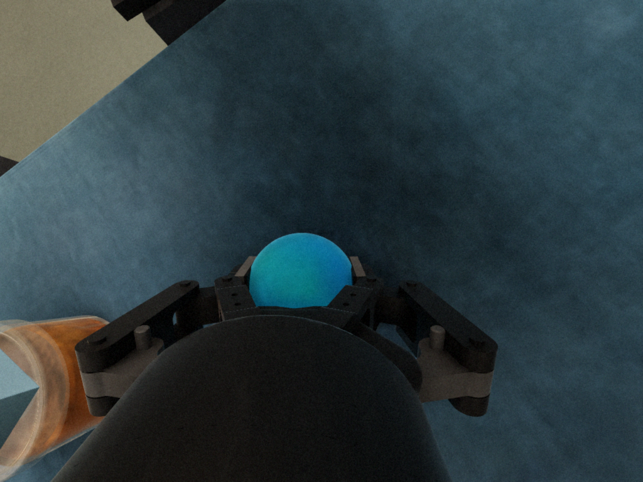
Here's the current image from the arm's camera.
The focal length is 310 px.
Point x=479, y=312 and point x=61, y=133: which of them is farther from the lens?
point x=61, y=133
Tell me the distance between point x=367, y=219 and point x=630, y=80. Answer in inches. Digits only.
7.1
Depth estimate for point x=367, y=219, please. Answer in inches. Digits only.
8.2
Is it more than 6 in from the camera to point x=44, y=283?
Yes.
